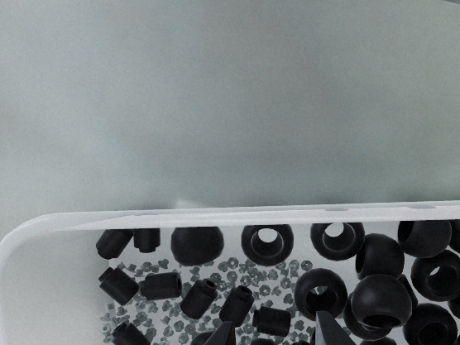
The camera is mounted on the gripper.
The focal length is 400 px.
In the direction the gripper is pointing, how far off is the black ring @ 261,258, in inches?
1.1 in

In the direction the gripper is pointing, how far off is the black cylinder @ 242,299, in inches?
1.0 in

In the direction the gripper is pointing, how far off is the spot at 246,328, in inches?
1.2 in

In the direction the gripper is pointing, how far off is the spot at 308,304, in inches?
1.1 in

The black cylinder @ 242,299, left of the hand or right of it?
left

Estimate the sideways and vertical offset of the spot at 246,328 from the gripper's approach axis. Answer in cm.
1.0 cm to the left, 2.6 cm down

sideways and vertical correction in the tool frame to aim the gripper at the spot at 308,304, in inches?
0.4 in to the right, 0.5 in down

